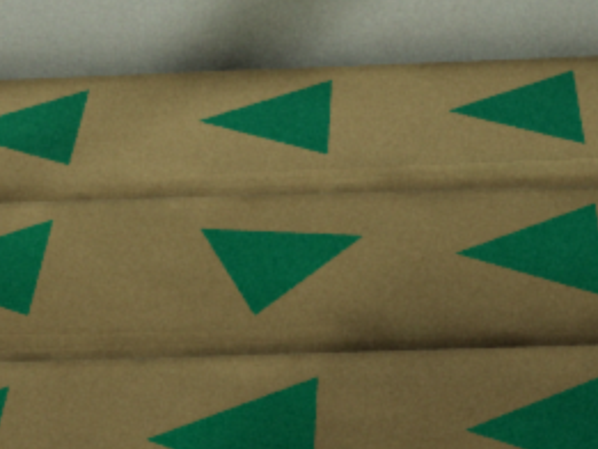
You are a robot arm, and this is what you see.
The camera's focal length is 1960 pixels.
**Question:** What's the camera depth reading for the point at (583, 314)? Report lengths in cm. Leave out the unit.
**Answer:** 12.3

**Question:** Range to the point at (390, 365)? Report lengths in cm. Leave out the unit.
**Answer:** 11.9

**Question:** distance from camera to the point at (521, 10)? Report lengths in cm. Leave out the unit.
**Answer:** 15.1

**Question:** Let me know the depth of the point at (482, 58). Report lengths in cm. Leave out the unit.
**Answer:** 15.4

